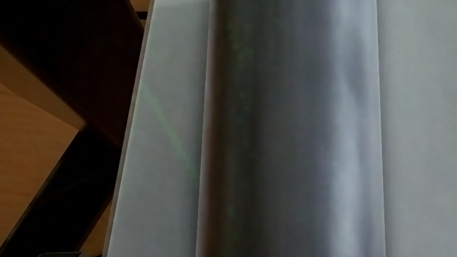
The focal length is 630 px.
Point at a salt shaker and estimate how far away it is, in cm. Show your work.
Location: (299, 8)
Endpoints: (203, 117), (380, 117)
Span in the image = 380 − 203 = 177 px
Actual span ≈ 3.0 cm
Depth = focal length × actual span ÷ span in the image = 630 × 3.0 ÷ 177 = 10.7 cm
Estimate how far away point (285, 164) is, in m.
0.09
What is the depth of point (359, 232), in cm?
9.4
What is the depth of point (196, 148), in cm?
12.8
